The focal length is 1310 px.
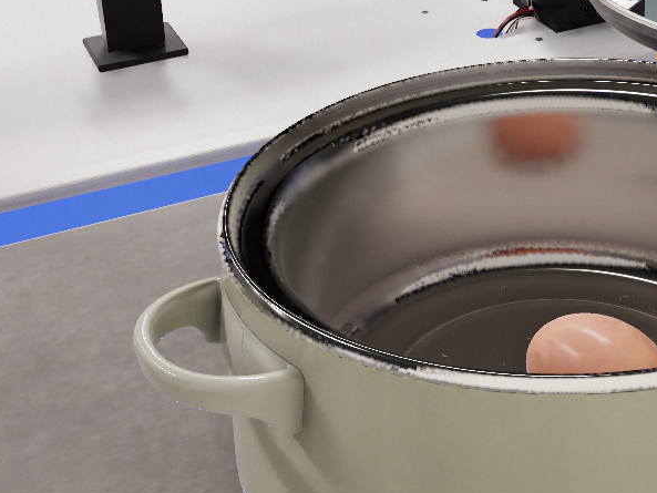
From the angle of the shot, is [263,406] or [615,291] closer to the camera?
[263,406]

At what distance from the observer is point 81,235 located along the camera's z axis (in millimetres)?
747

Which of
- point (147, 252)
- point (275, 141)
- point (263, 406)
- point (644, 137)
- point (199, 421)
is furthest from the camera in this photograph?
point (147, 252)

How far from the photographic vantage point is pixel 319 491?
1.346 ft

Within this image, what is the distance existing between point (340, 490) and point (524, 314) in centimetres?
16.5

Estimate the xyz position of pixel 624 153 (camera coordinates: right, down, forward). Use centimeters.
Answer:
(12.4, -3.9, 54.5)

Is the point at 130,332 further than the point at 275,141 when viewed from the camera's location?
Yes

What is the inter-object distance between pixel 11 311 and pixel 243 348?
289 mm

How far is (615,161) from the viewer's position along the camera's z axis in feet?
1.799

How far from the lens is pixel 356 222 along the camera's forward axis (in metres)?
0.535

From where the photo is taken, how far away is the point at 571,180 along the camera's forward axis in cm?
55.9

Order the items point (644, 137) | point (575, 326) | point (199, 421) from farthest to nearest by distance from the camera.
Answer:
1. point (199, 421)
2. point (644, 137)
3. point (575, 326)

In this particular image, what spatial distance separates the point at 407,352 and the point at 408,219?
0.199 ft

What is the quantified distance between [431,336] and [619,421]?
0.603 feet

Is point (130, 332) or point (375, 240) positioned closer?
point (375, 240)

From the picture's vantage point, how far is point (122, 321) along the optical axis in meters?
0.661

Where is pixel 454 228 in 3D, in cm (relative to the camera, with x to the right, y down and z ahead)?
(5.5, -0.8, 56.7)

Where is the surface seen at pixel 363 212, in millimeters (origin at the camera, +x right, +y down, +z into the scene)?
(15, -14, 537)

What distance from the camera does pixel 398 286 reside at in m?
0.562

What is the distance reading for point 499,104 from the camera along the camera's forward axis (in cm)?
54.6

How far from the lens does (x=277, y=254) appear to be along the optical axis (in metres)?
0.454

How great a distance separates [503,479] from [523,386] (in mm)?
32

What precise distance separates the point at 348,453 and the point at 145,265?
0.338 m
